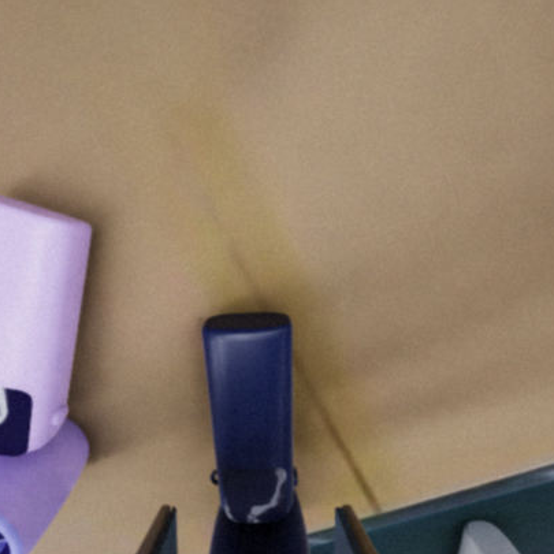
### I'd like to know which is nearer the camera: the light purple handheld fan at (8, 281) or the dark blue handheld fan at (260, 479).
The light purple handheld fan.

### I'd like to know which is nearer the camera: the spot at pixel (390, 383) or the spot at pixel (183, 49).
The spot at pixel (183, 49).

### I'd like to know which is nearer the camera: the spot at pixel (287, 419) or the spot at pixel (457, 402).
The spot at pixel (287, 419).

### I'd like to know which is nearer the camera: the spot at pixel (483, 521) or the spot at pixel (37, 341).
The spot at pixel (37, 341).

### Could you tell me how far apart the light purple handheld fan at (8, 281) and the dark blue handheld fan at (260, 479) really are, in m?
~0.126 m.

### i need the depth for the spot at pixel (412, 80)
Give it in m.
~0.106 m.

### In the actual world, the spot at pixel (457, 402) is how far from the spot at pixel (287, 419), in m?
~0.105 m.

